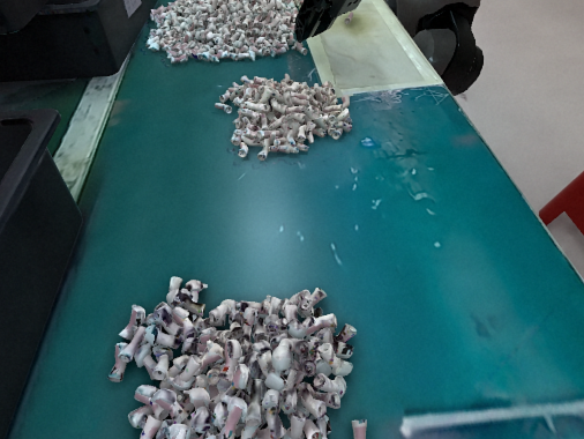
Depth of point (242, 46) from the viewer?

0.498 metres

Could you estimate how far point (43, 25) is from the camera?

0.416 metres

I want to know how far point (256, 436) is from the camera.

0.203 metres

